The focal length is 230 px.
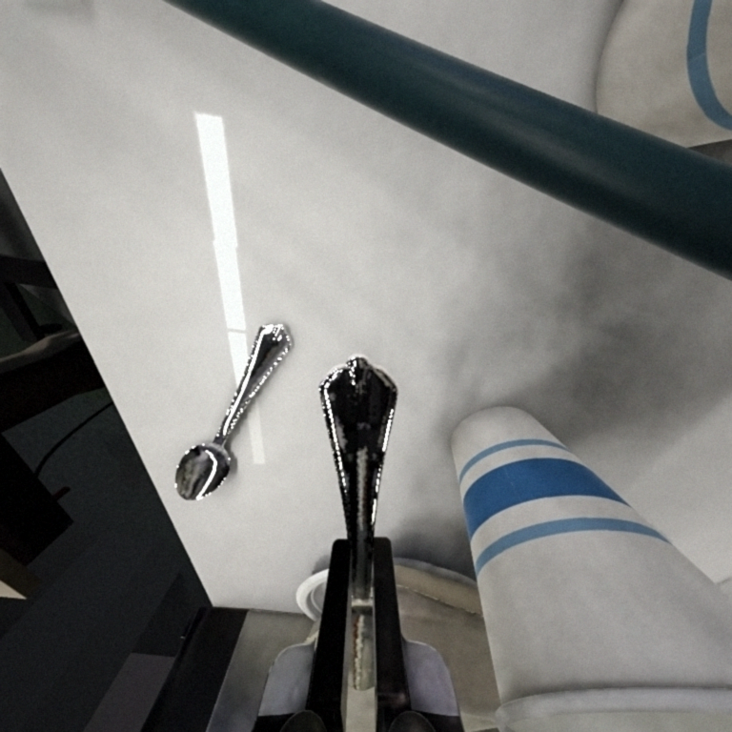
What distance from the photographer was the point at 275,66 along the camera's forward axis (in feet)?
0.28

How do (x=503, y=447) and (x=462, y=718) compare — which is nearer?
(x=503, y=447)

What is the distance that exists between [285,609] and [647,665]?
17.88 inches

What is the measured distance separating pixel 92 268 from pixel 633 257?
0.27 m

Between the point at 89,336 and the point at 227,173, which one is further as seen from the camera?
the point at 89,336

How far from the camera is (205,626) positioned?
0.33 m

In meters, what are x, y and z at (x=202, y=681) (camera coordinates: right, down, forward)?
(-0.205, 0.396, 0.289)

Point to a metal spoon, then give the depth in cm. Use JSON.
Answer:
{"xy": [205, 467], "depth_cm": 18.9}

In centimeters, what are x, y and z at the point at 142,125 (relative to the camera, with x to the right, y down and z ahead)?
(-9.2, -9.9, 9.5)

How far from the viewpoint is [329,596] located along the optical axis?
6.8 cm

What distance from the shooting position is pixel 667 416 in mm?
151

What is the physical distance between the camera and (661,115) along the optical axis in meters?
0.07

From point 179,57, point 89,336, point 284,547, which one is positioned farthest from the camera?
point 284,547

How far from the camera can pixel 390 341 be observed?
0.14 m

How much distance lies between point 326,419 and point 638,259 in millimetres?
162

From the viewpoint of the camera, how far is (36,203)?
10.9 centimetres

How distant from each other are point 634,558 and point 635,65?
0.15 meters

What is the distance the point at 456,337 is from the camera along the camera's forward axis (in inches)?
5.20
